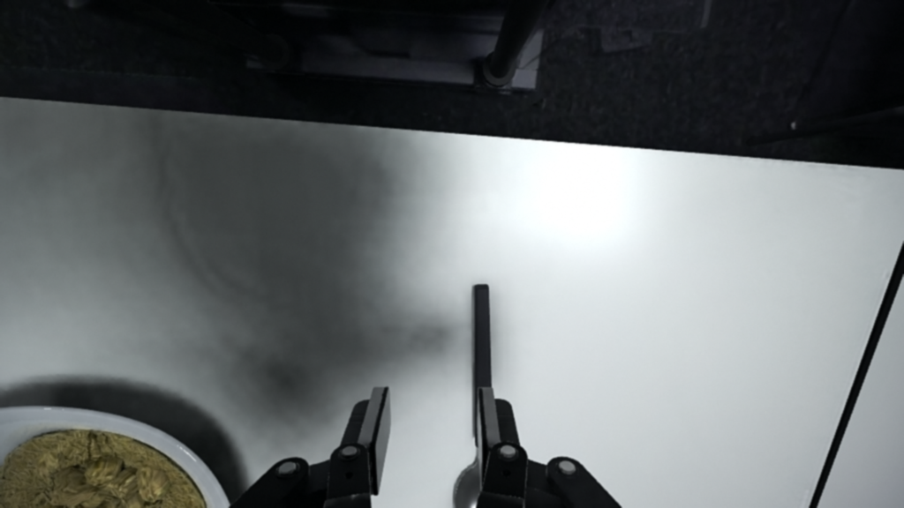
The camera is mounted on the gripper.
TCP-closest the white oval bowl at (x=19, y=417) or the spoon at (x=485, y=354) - The spoon.
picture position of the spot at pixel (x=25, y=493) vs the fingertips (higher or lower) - Lower.
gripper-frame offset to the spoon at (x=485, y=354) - 3 centimeters to the right, 2 centimeters down, 8 centimeters forward.
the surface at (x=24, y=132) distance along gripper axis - 10 centimeters.
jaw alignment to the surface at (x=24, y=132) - 25 centimeters to the left, 12 centimeters up.
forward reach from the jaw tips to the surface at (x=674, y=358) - 9 centimeters.
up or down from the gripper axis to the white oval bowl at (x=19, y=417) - Down.
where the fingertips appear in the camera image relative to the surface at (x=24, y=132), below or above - Below.
